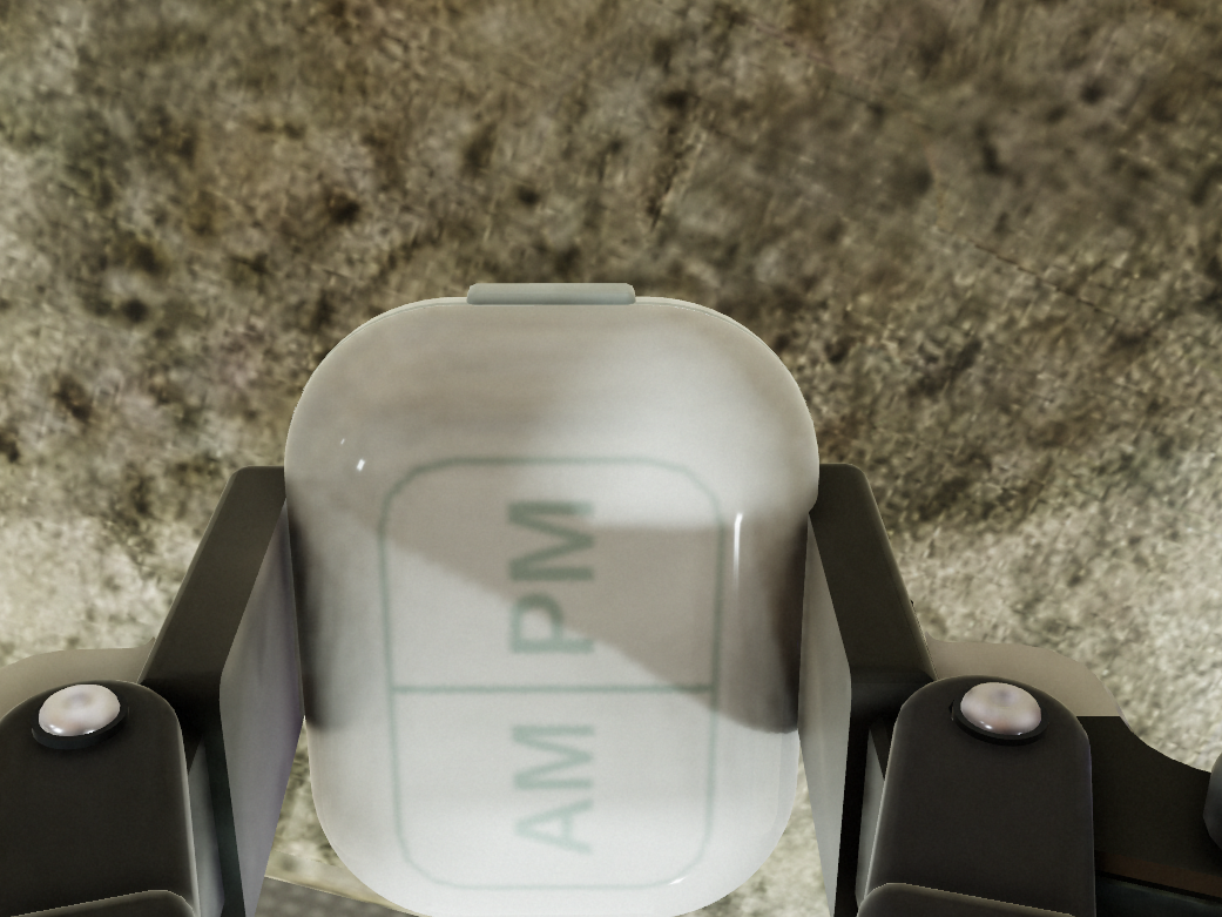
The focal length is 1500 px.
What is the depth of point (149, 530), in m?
0.27
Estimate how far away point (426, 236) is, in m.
0.24
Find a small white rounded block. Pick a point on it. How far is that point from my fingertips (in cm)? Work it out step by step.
Where the fingertips would meet: pixel (555, 553), depth ≈ 14.1 cm
Small white rounded block: pixel (503, 756), depth ≈ 12.8 cm
Ahead = object depth − fingertip depth = 12.8 − 14.1 = -1.3 cm
Right of the fingertips ≈ -0.4 cm
Down from the fingertips ≈ 1.6 cm
Distance = √(ahead² + right² + down²) = √((-1.3)² + (-0.4)² + 1.6²) = 2.1 cm
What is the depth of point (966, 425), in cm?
26.0
